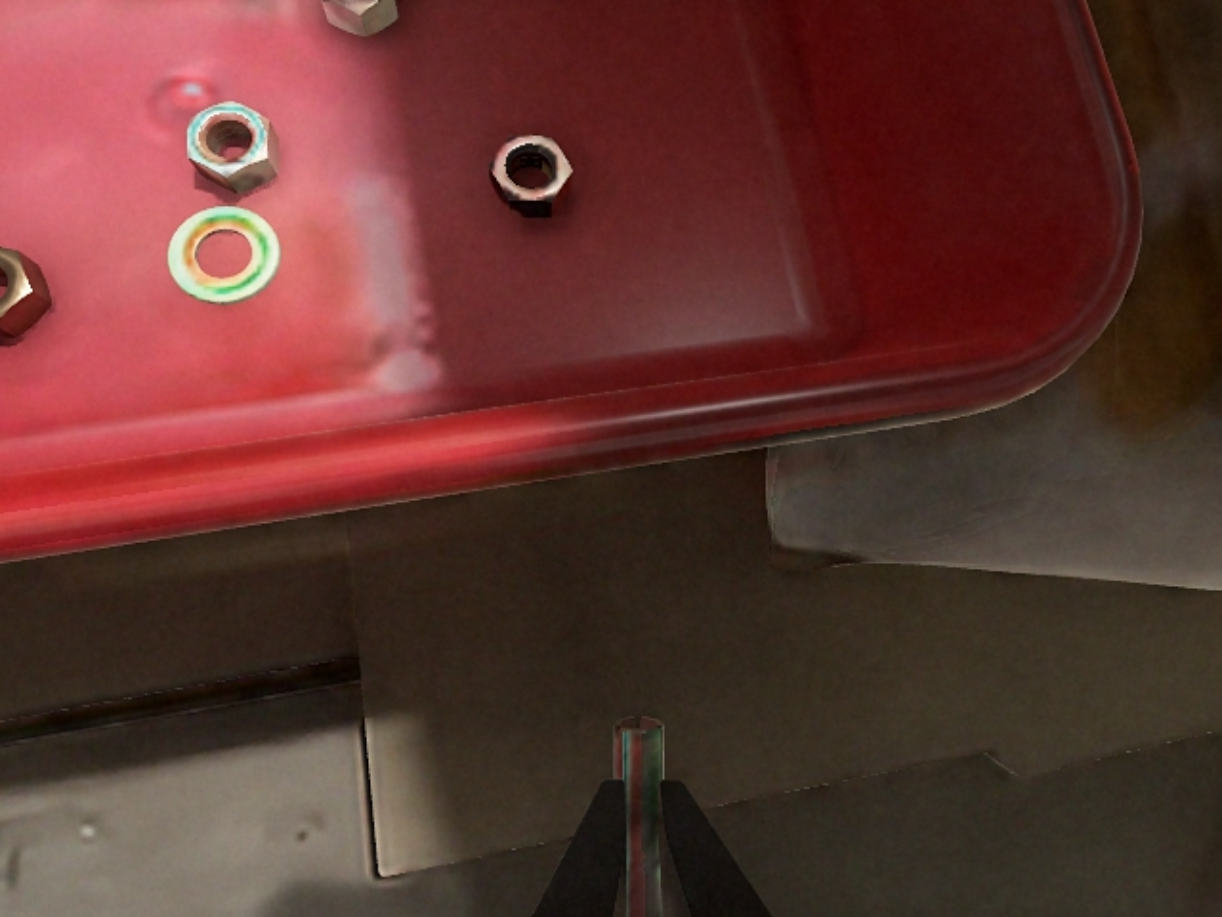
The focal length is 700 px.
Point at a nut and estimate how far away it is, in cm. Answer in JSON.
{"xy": [505, 184], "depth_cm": 11.1}
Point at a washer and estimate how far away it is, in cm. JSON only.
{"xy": [220, 220], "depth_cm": 11.0}
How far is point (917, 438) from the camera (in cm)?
14.4
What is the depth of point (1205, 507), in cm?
11.9
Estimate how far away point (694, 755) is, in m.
0.197
